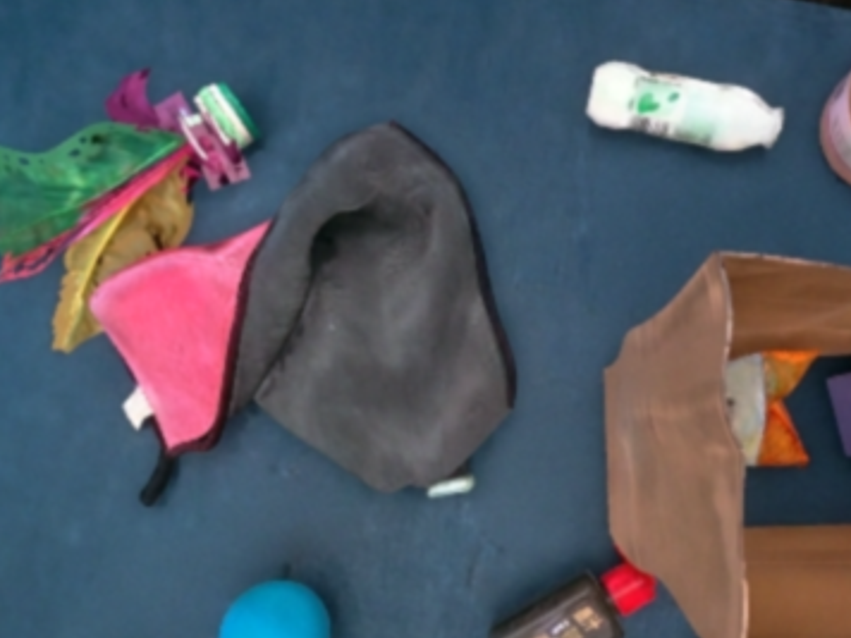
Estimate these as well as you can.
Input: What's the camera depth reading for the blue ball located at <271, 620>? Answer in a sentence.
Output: I'd say 36.0 centimetres.
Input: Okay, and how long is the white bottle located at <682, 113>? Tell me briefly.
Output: Around 11.6 centimetres, longest side.
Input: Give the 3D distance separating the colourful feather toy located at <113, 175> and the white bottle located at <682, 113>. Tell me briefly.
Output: Just about 34.5 centimetres.
